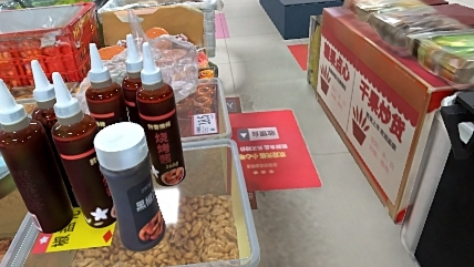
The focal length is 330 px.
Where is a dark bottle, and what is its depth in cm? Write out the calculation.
Pixel: (135, 201)
Edges: (115, 209), (157, 198)
Apparent span = √((157 - 115)² + (209 - 198)²) = 43 px
Physical span ≈ 4.8 cm
Distance = focal length × physical span / apparent span = 330 × 4.8 / 43 = 36.8 cm
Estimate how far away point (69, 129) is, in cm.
36.7
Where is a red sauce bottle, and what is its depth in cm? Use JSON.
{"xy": [49, 212], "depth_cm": 41.8}
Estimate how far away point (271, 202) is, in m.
1.715
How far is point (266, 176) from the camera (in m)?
1.875
